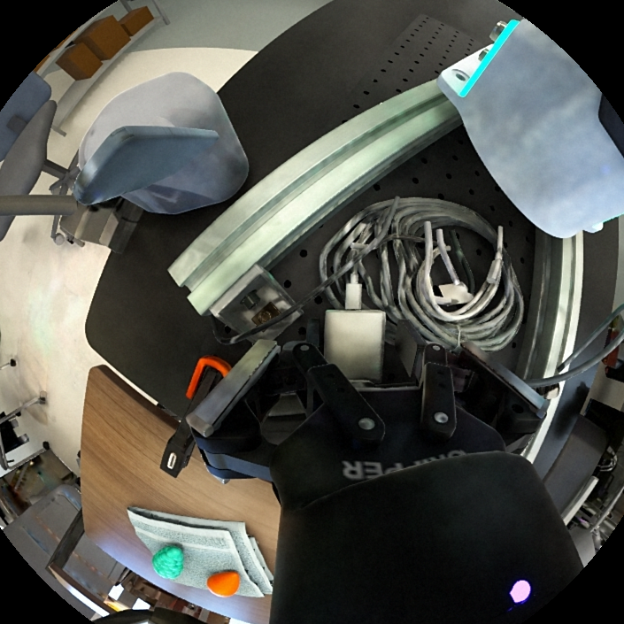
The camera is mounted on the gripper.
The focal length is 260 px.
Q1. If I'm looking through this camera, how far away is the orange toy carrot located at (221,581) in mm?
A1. The depth is 175 millimetres.

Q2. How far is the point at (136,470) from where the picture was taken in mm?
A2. 207 millimetres from the camera.

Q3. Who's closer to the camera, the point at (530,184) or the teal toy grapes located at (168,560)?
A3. The point at (530,184), by the look of it.

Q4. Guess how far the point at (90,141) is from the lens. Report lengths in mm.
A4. I'd estimate 91 millimetres.

